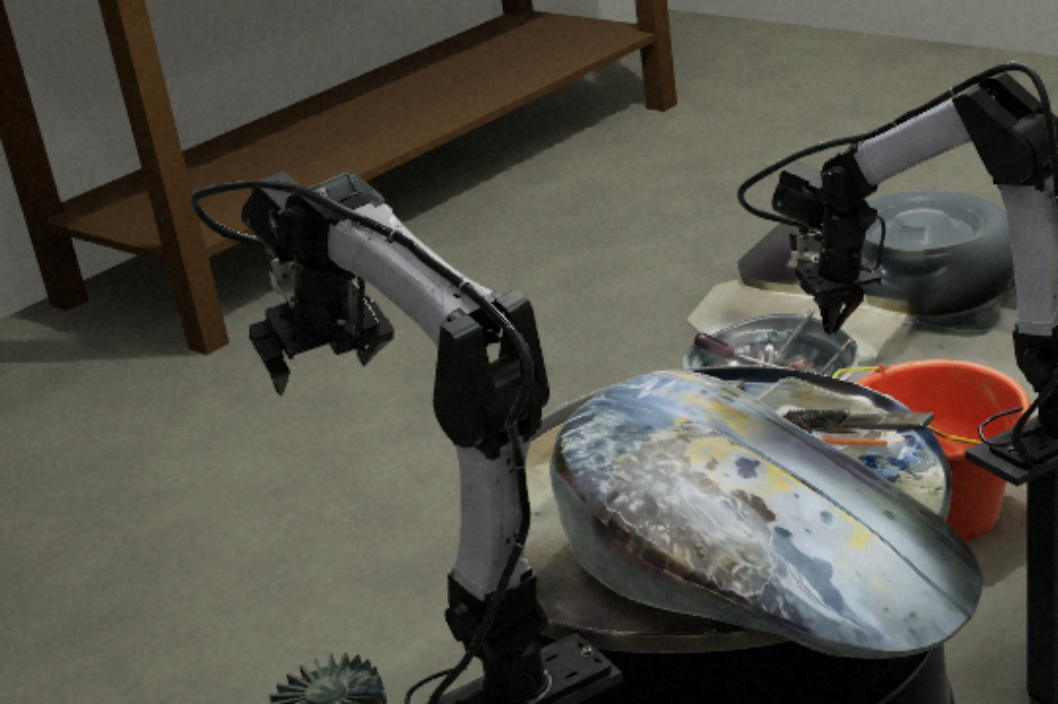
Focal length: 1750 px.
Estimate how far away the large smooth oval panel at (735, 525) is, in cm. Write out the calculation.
True size: about 49.7 cm
Opposite edges: (565, 422), (937, 647)
Size in the image = sqrt((937 - 565)^2 + (647 - 422)^2) = 435 px
Distance = focal length * true size / size in the image = 1750 * 49.7 / 435 = 199.9 cm
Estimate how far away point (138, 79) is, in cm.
333.5
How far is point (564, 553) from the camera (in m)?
2.11
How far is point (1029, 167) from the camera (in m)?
2.02
